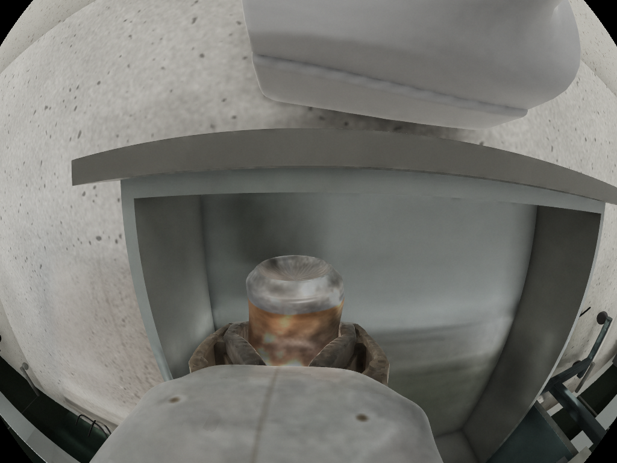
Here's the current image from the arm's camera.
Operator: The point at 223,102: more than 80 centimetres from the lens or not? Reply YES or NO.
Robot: NO
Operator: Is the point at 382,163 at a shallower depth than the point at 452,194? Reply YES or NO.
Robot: YES
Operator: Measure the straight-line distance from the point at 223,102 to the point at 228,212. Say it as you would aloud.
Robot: Twenty-four centimetres
